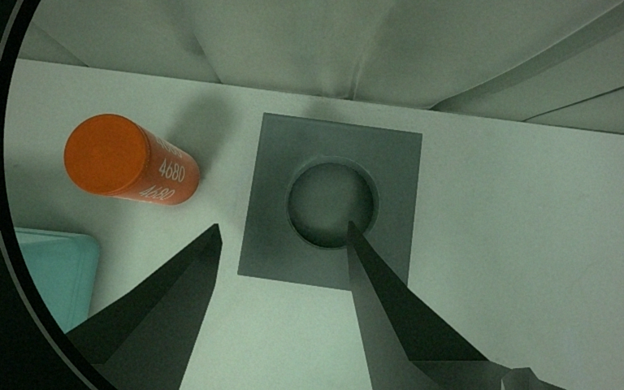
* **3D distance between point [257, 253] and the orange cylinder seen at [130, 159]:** 9 centimetres
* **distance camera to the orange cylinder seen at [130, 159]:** 16 centimetres
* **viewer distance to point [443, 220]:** 24 centimetres
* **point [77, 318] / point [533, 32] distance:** 34 centimetres
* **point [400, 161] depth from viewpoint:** 16 centimetres
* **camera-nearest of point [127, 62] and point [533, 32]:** point [533, 32]
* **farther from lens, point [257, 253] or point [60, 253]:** point [60, 253]
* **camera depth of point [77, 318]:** 22 centimetres
